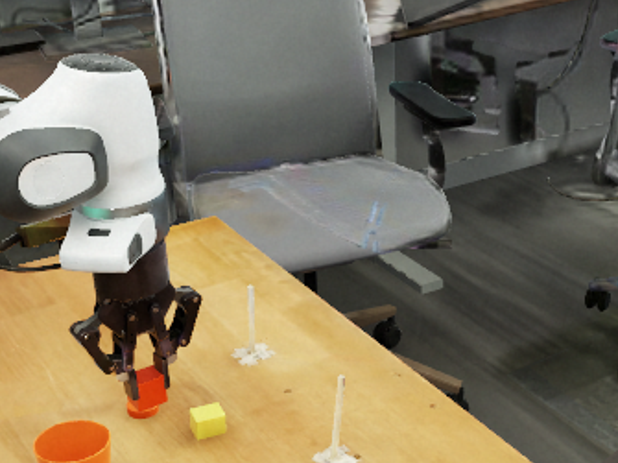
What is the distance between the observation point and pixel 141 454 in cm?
131.6

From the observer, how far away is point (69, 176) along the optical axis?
1.056 meters

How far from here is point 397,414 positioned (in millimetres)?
1366

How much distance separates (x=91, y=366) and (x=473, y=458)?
19.91 inches

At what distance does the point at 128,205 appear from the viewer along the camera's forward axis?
3.650 ft

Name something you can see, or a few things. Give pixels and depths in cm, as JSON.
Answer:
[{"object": "post", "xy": [331, 462], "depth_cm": 128.0}]

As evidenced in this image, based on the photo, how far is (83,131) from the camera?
1.063 meters

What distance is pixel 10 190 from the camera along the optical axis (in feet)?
3.400

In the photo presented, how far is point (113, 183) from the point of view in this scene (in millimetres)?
1102

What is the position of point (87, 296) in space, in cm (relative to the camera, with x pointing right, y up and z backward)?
(-30.8, -9.0, -167.2)

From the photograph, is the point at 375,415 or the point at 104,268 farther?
the point at 375,415

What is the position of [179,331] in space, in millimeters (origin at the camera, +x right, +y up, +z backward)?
(-136, -105, -1257)

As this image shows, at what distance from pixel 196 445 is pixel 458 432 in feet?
0.964

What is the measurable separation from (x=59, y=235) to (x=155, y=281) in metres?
0.111

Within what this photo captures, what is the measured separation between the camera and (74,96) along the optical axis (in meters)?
1.062

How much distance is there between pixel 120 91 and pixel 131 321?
243 mm
